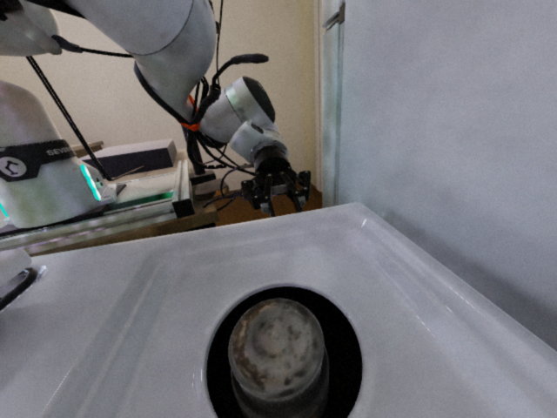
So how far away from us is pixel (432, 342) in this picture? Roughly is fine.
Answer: roughly 13 centimetres
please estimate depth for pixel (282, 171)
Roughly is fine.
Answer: roughly 41 centimetres
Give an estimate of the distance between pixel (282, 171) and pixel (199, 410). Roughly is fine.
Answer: roughly 35 centimetres
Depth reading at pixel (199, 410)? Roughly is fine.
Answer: roughly 11 centimetres
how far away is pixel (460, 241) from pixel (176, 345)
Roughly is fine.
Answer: roughly 25 centimetres
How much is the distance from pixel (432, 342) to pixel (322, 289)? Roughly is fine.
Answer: roughly 8 centimetres
